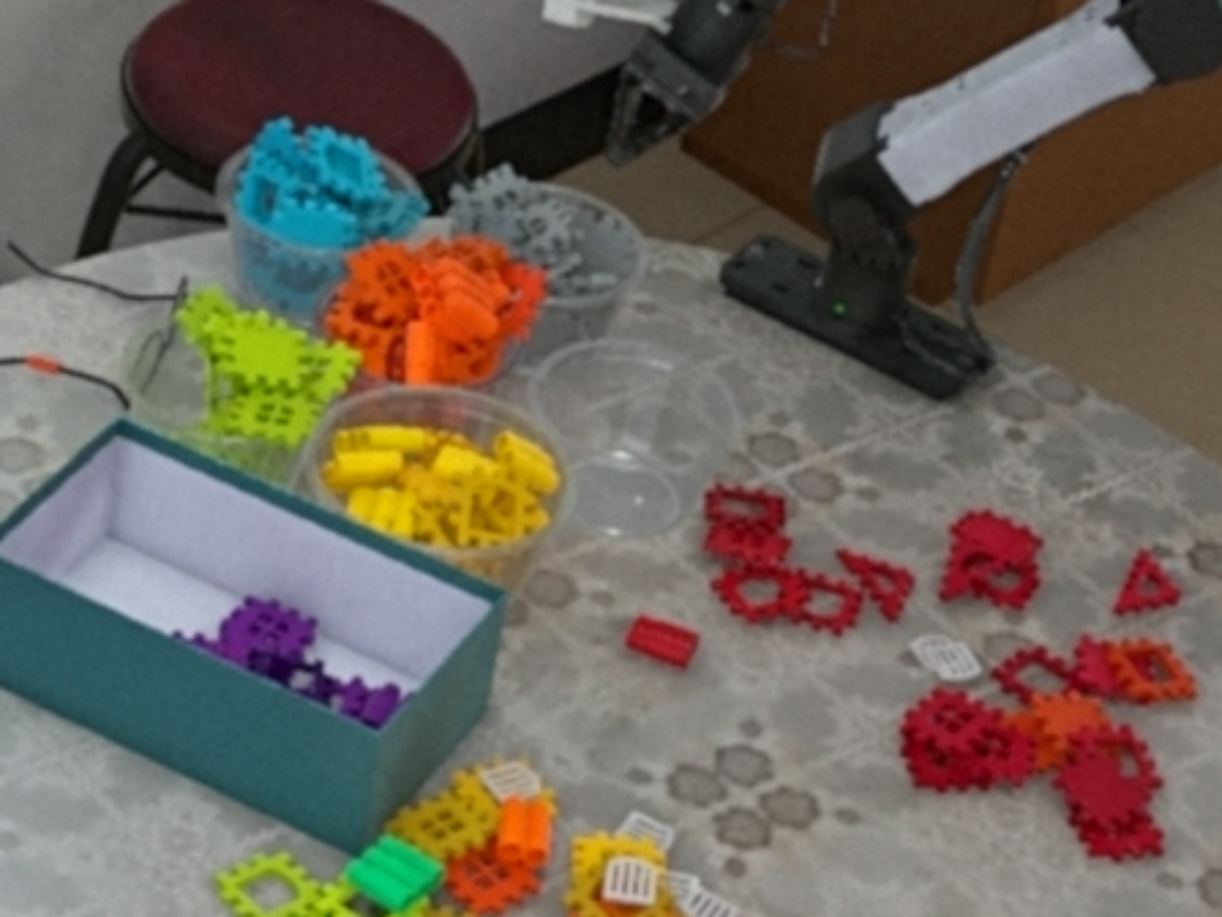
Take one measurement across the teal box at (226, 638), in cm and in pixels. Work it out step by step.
Actual size ≈ 19.4 cm
Edges: (166, 769), (293, 494)
Size in the image = sqrt((293 - 166)^2 + (769 - 494)^2) = 303 px
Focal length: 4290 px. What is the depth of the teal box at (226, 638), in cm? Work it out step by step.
Distance = focal length * actual size / size in the image = 4290 * 19.4 / 303 = 274.7 cm
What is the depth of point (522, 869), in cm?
252.8
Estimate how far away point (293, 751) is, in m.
2.51
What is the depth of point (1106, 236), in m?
4.54
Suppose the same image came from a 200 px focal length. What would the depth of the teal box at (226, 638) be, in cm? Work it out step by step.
Distance = focal length * actual size / size in the image = 200 * 19.4 / 303 = 12.8 cm
